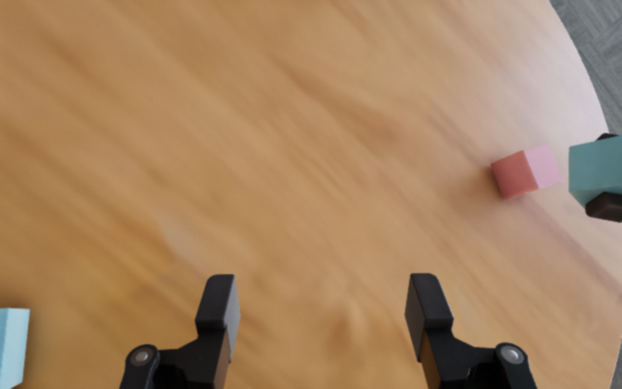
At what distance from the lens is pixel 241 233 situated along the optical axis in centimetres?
22.0

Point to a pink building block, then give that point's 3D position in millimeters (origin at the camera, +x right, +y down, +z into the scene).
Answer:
(532, 160), at (158, -24, 282)

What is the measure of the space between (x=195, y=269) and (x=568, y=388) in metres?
0.268

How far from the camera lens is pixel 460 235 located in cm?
27.8

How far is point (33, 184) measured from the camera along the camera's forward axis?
189mm

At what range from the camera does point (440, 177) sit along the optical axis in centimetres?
28.6

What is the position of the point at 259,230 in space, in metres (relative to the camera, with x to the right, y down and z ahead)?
(-0.029, 0.021, 0.225)

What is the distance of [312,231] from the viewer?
0.237 metres

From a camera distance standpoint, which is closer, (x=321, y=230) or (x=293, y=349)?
(x=293, y=349)

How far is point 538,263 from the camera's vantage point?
0.982 feet

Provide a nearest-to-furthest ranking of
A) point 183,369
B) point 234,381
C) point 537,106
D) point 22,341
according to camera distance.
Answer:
point 183,369 → point 22,341 → point 234,381 → point 537,106

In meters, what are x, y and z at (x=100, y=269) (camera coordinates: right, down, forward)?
(-0.101, 0.036, 0.190)

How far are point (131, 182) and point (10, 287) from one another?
69 mm

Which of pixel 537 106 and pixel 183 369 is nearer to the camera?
pixel 183 369

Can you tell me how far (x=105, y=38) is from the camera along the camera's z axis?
0.222 m

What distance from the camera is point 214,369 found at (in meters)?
0.096

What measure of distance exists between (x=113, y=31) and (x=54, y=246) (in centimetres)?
12.3

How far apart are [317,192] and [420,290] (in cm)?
13.7
